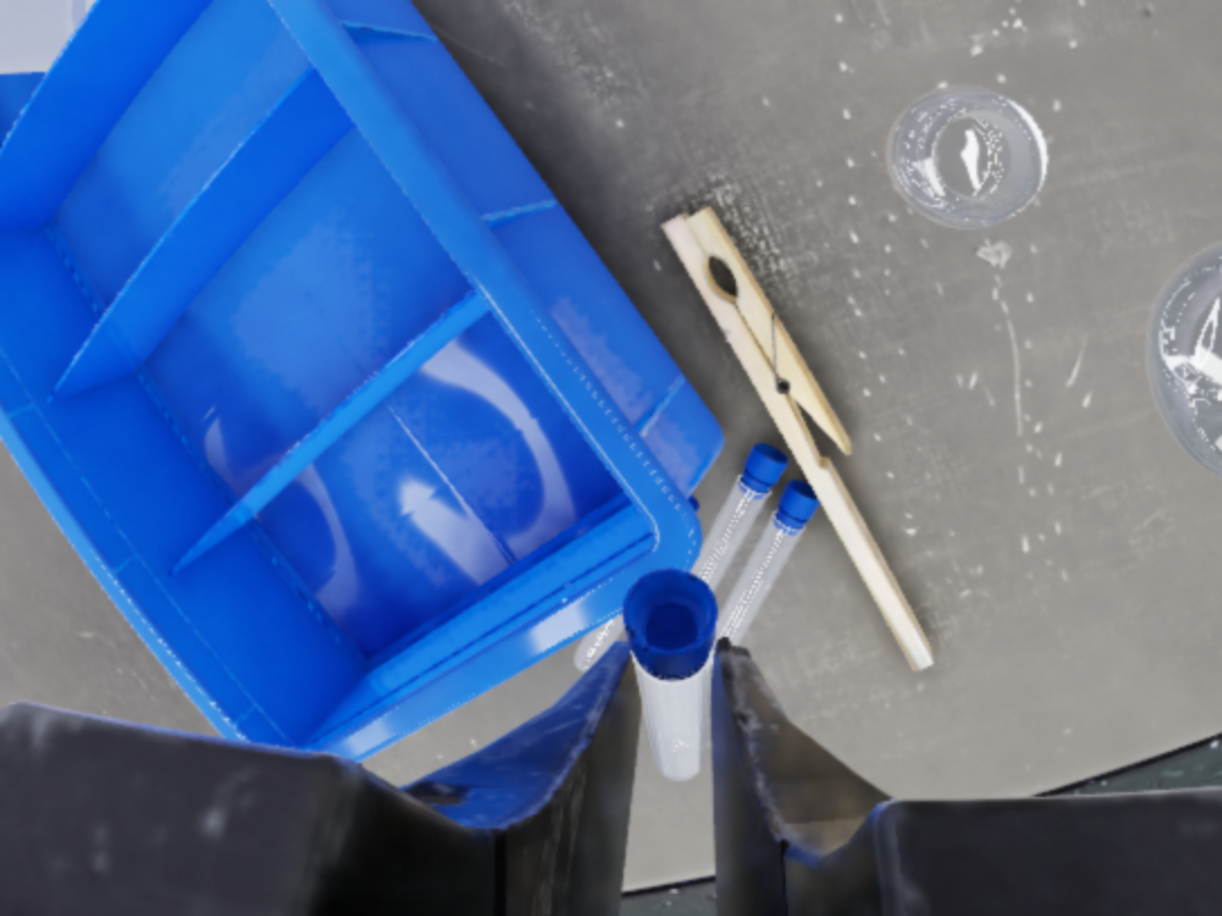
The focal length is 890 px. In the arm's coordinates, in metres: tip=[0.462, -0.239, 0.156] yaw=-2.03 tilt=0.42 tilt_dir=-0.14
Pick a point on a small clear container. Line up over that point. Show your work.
Small clear container: at (968, 147)
Where the gripper would land: (763, 391)
Error right in the picture ≈ 0.059 m
Error up in the picture ≈ 0.082 m
Picture right, in the arm's axes = (cos(yaw), sin(yaw)) = (cos(-2.03), sin(-2.03)) = (-0.443, -0.896)
Picture up, in the arm's axes = (-sin(yaw), cos(yaw)) = (0.896, -0.443)
Move = error right × picture right + error up × picture up = 0.059 × (-0.443, -0.896) + 0.082 × (0.896, -0.443) = (0.047, -0.089) m
Goal = tip + move = (0.462, -0.239) + (0.047, -0.089) = (0.509, -0.328) m
Distance to move = √(0.047² + (-0.089)²) = 0.101 m
Lined up before moving (within 0.02 m)? 0.101 ≥ 0.02, so no
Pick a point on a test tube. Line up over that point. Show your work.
Test tube: at (741, 512)
Where the gripper would land: (763, 391)
Error right in the picture ≈ -0.005 m
Error up in the picture ≈ -0.042 m
Picture right, in the arm's axes = (cos(yaw), sin(yaw)) = (cos(-2.03), sin(-2.03)) = (-0.443, -0.896)
Picture up, in the arm's axes = (-sin(yaw), cos(yaw)) = (0.896, -0.443)
Move = error right × picture right + error up × picture up = -0.005 × (-0.443, -0.896) + (-0.042) × (0.896, -0.443) = (-0.035, 0.023) m
Goal = tip + move = (0.462, -0.239) + (-0.035, 0.023) = (0.427, -0.216) m
Distance to move = √((-0.035)² + 0.023²) = 0.042 m
Lined up before moving (within 0.02 m)? 0.042 ≥ 0.02, so no
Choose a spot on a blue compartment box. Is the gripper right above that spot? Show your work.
Blue compartment box: at (484, 460)
Where the gripper would land: (763, 391)
Error right in the picture ≈ -0.098 m
Error up in the picture ≈ -0.033 m
Picture right, in the arm's axes = (cos(yaw), sin(yaw)) = (cos(-2.03), sin(-2.03)) = (-0.443, -0.896)
Picture up, in the arm's axes = (-sin(yaw), cos(yaw)) = (0.896, -0.443)
Move = error right × picture right + error up × picture up = -0.098 × (-0.443, -0.896) + (-0.033) × (0.896, -0.443) = (0.014, 0.102) m
Goal = tip + move = (0.462, -0.239) + (0.014, 0.102) = (0.476, -0.137) m
Distance to move = √(0.014² + 0.102²) = 0.103 m
Lined up (within 0.02 m)? 0.103 ≥ 0.02, so no
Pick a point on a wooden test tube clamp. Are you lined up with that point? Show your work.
Wooden test tube clamp: at (761, 320)
Where the gripper would land: (763, 391)
Error right in the picture ≈ -0.001 m
Error up in the picture ≈ 0.023 m
Picture right, in the arm's axes = (cos(yaw), sin(yaw)) = (cos(-2.03), sin(-2.03)) = (-0.443, -0.896)
Picture up, in the arm's axes = (-sin(yaw), cos(yaw)) = (0.896, -0.443)
Move = error right × picture right + error up × picture up = -0.001 × (-0.443, -0.896) + 0.023 × (0.896, -0.443) = (0.021, -0.009) m
Goal = tip + move = (0.462, -0.239) + (0.021, -0.009) = (0.483, -0.248) m
Distance to move = √(0.021² + (-0.009)²) = 0.023 m
Lined up (within 0.02 m)? 0.023 ≥ 0.02, so no
